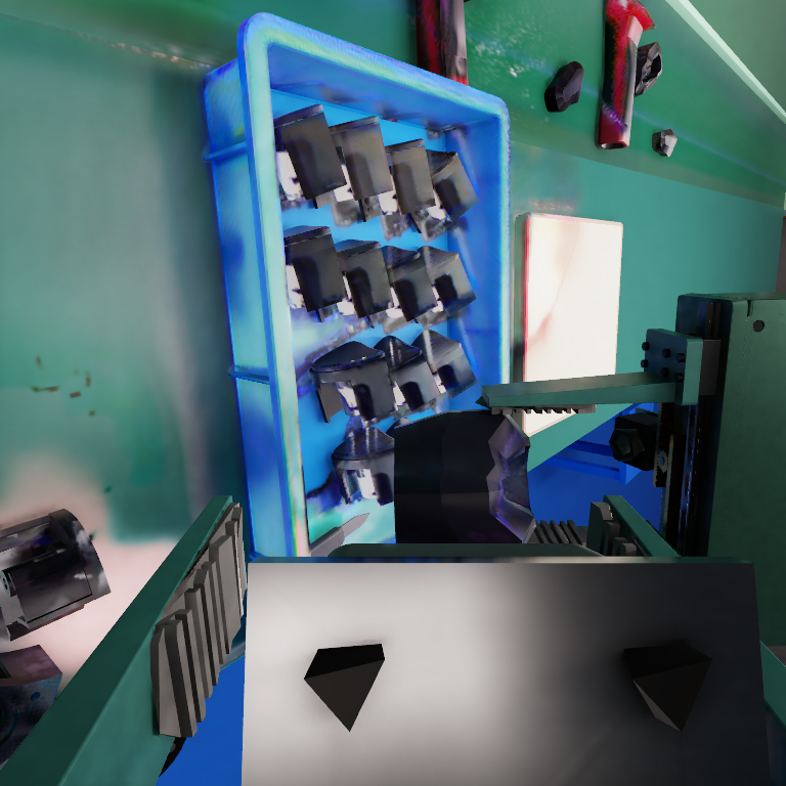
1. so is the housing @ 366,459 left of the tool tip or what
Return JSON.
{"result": true}
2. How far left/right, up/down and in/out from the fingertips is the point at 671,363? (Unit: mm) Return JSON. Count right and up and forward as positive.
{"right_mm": 109, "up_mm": 17, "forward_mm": 106}
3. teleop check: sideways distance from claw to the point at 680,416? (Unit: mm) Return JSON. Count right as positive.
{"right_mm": 126}
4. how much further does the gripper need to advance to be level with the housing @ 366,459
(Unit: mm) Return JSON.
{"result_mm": 330}
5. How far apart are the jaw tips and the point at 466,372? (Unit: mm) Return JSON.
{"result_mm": 437}
